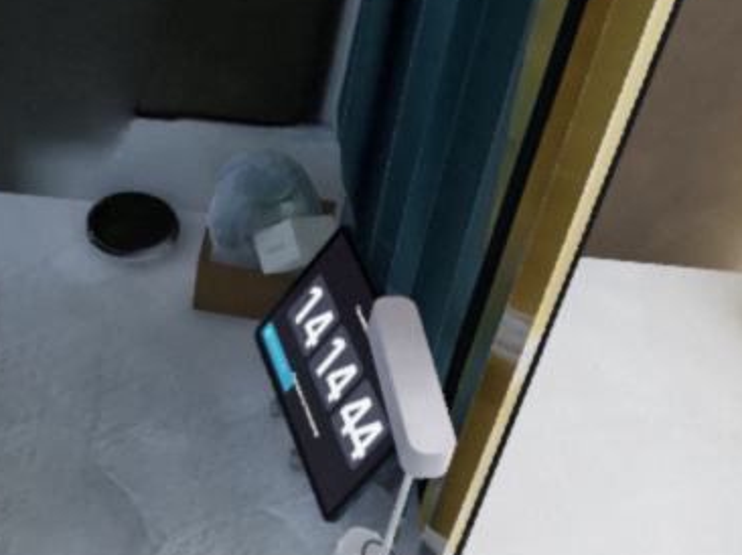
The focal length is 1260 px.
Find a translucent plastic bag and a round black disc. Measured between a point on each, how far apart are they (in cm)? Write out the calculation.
Translucent plastic bag: pixel (252, 179), depth: about 131.3 cm
Round black disc: pixel (140, 240), depth: about 141.1 cm
Difference in the image plane: about 15.2 cm
Depth difference = 141.1 - 131.3 = 9.8 cm
Total distance = sqrt(difference in the image plane^2 + depth difference^2) = sqrt(15.2^2 + 9.8^2) = 18.1 cm
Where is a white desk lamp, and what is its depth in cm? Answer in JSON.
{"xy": [420, 454], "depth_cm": 85.8}
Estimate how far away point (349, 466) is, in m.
1.172
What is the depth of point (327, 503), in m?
1.183
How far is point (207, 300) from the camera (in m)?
1.369
